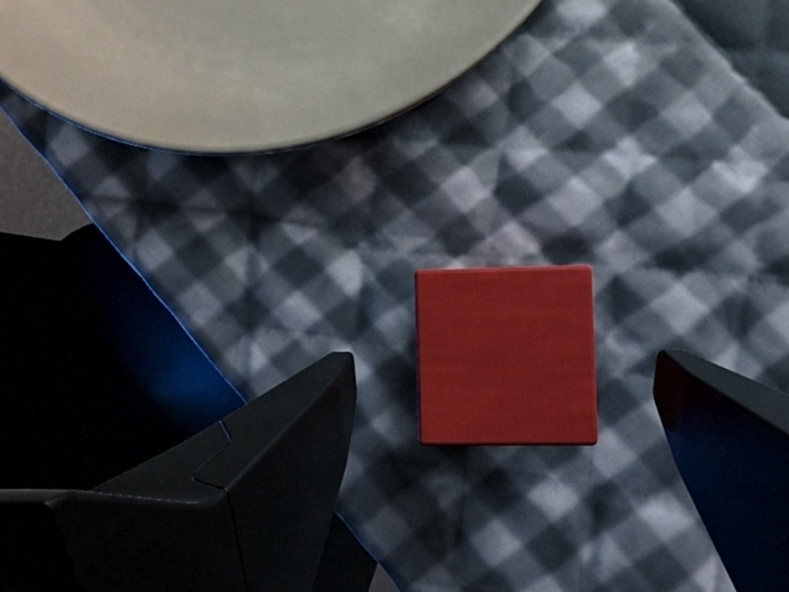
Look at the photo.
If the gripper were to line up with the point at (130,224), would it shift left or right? My answer: left.
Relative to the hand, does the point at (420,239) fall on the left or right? The point at (420,239)? left.
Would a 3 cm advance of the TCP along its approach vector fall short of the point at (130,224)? Yes
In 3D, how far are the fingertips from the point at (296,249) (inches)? 3.1 in away.
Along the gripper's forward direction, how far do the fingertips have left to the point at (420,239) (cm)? 5.7 cm along the approach axis.
